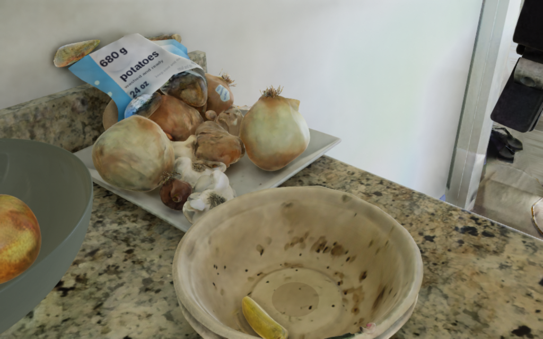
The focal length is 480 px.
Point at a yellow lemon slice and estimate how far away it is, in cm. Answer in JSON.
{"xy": [255, 317], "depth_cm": 40.2}
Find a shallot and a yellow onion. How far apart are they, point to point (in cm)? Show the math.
Shallot: pixel (176, 199), depth ≈ 52.1 cm
Yellow onion: pixel (147, 162), depth ≈ 54.6 cm
Offset in the image plane ≈ 5.6 cm
Depth offset = 54.6 - 52.1 = 2.5 cm
Distance = √(offset in the image plane² + depth offset²) = √(5.6² + 2.5²) = 6.1 cm
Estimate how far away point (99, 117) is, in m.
0.687
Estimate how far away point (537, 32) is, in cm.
23.6
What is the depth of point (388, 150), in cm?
150.1
